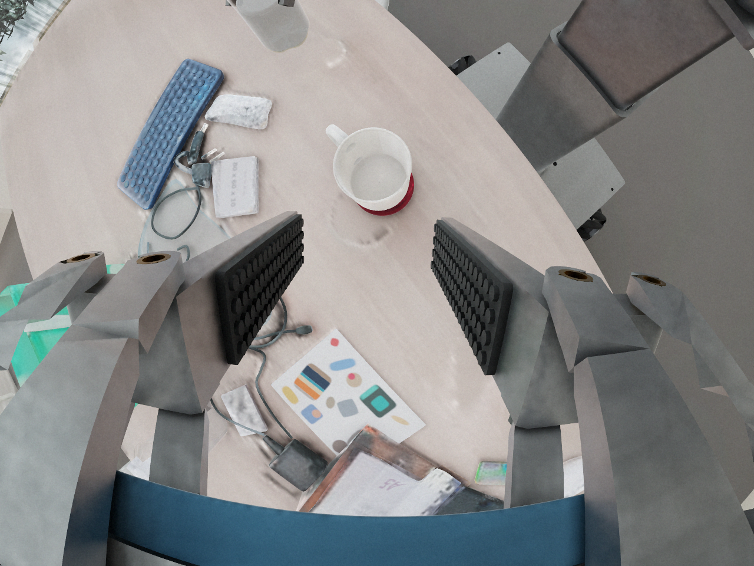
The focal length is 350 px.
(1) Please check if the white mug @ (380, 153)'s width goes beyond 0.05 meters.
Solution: Yes.
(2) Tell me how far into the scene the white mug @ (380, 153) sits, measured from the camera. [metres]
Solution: 0.448 meters.
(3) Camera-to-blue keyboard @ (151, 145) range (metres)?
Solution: 0.493 meters.
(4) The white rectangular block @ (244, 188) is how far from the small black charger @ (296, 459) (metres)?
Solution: 0.429 meters.
